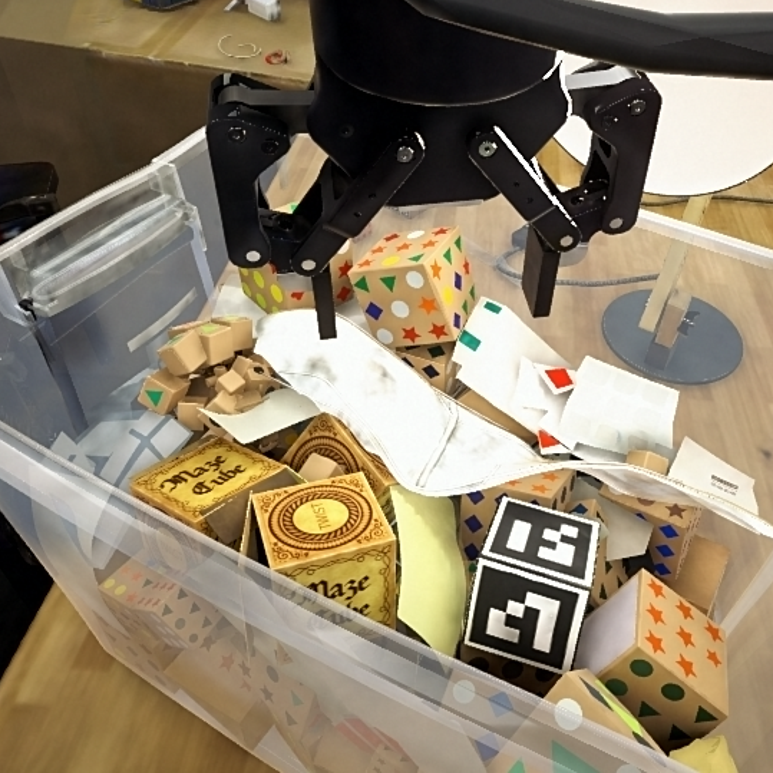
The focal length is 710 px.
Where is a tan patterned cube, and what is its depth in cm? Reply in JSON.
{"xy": [410, 293], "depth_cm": 43.6}
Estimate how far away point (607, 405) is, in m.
0.455
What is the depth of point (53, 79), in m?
1.335
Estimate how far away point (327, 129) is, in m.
0.215
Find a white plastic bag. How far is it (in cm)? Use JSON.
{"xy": [393, 405], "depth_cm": 41.2}
